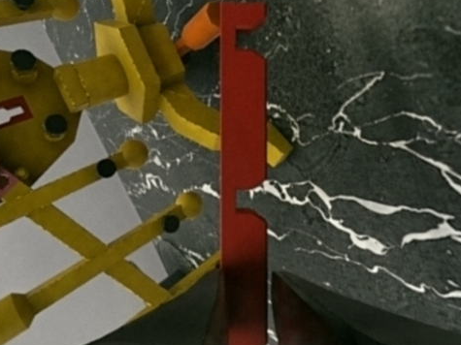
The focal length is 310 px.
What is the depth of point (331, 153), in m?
0.168
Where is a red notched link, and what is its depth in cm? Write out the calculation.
Pixel: (246, 316)
Edge pixels: (220, 226), (267, 226)
Span in the image = 267 - 220 = 47 px
True span ≈ 1.5 cm
Depth = focal length · true span / span in the image = 310 · 1.5 / 47 = 9.9 cm
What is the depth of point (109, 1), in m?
0.306
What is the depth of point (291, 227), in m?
0.226
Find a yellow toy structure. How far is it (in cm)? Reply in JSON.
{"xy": [9, 324], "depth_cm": 14.6}
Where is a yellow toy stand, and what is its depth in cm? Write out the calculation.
Pixel: (121, 63)
Edge pixels: (98, 21), (131, 117)
Span in the image = √((131 - 98)² + (117 - 21)²) = 102 px
True span ≈ 6.2 cm
Depth = focal length · true span / span in the image = 310 · 6.2 / 102 = 18.8 cm
